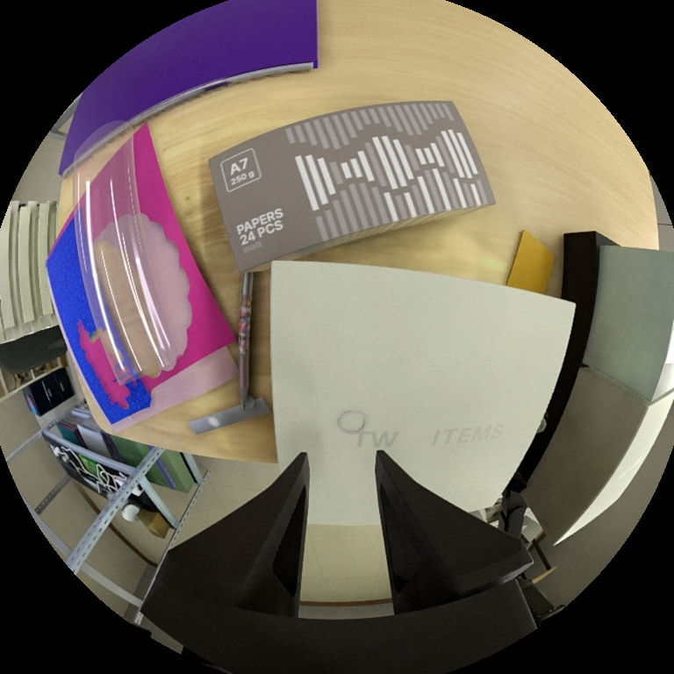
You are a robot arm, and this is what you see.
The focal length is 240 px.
**Question:** What is the depth gap between the gripper fingertips and the box seen at (593, 429), along the approach direction only?
**Answer:** approx. 0.9 in

**Question:** The gripper needs to line up with the grey-brown paper box seen at (314, 165); what side-to-side move does that take?
**Answer:** 0.6 in left

**Question:** Robot, how far forward along the gripper's pointing direction is point (485, 439) from your fingertips?
**Answer:** approx. 1.0 in

**Question:** what's the in-plane offset to point (391, 415) from the tool tip's line
**Answer:** 1.1 in right, 0.3 in up

**Question:** Tell me the along-axis distance from the gripper's tips to the pale pink card sheet seen at (204, 369).
**Answer:** approx. 5.1 in

**Question:** For the clear plastic sleeve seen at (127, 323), what's the left/right correction for the gripper?
**Answer:** 7.3 in left

